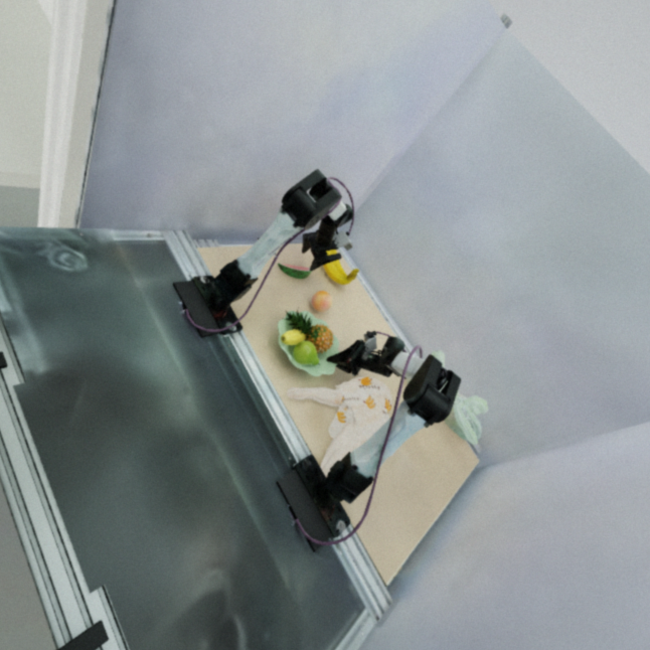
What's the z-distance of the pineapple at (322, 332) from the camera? 1.14m
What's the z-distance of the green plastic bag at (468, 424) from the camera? 1.31m
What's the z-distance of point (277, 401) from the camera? 1.02m
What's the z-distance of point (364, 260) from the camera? 1.69m
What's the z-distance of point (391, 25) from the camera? 0.96m
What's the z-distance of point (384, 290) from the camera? 1.65m
